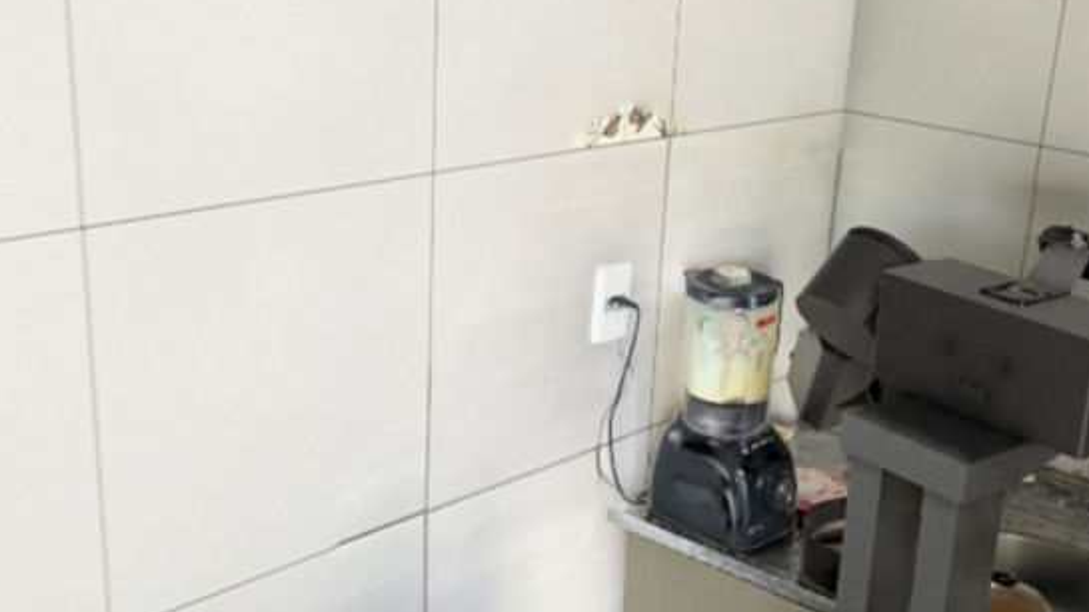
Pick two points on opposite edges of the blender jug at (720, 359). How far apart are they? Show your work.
Actual size ≈ 12.8 cm
Opposite edges: (685, 359), (775, 361)
Apparent size = √((775 − 685)² + (361 − 359)²) = 90 px
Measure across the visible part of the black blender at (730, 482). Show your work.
Actual size ≈ 22.2 cm
Opposite edges: (651, 472), (797, 492)
Apparent size = √((797 − 651)² + (492 − 472)²) = 147 px
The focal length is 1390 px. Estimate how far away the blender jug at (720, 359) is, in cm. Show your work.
Depth = focal length × actual size / apparent size = 1390 × 12.8 / 90 = 197.7 cm
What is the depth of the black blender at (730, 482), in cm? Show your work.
Depth = focal length × actual size / apparent size = 1390 × 22.2 / 147 = 209.9 cm
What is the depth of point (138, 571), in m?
1.520
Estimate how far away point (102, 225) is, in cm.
137.8
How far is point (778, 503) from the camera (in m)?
2.015
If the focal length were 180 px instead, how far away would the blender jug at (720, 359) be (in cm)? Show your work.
Depth = focal length × actual size / apparent size = 180 × 12.8 / 90 = 25.6 cm
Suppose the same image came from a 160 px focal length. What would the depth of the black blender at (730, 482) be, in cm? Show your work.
Depth = focal length × actual size / apparent size = 160 × 22.2 / 147 = 24.2 cm
